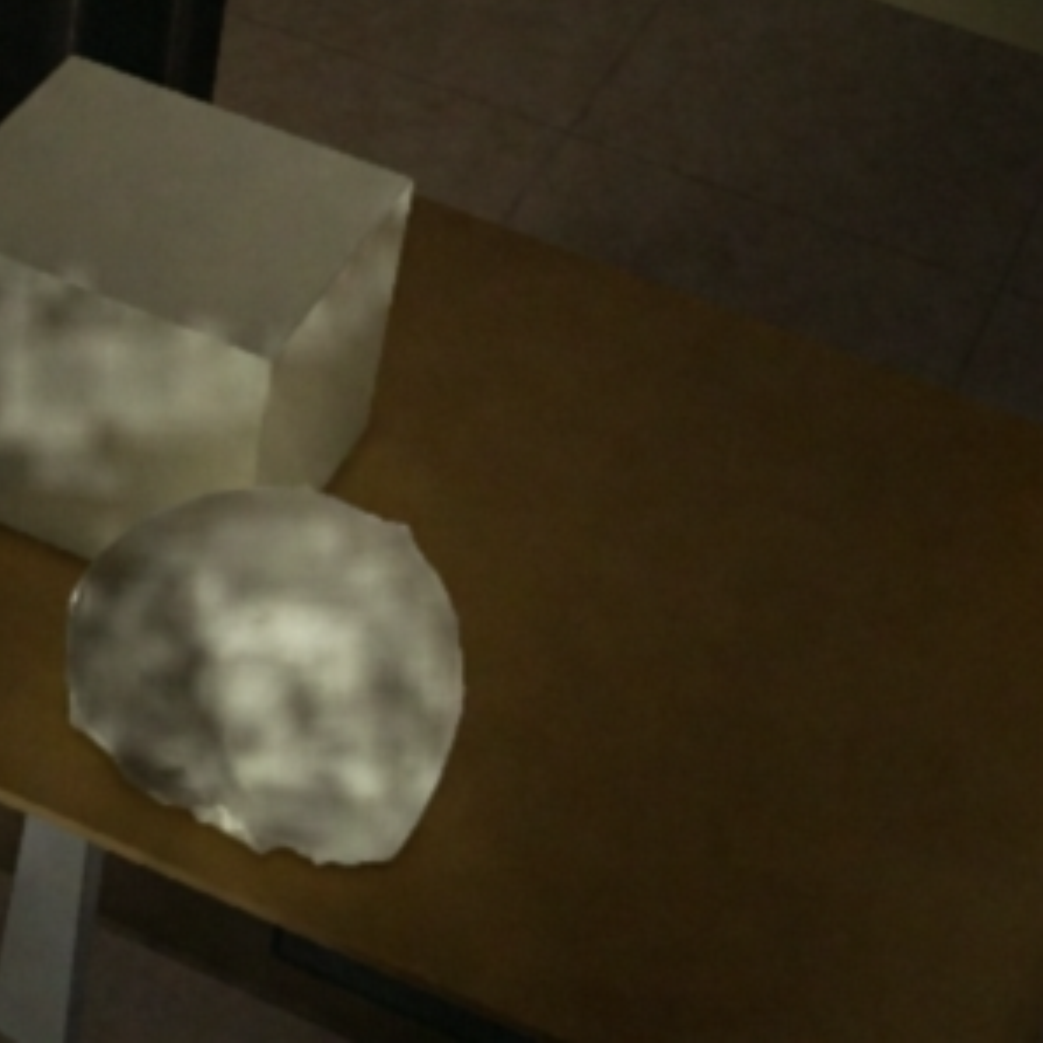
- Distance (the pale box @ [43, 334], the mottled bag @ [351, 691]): 0.3 m
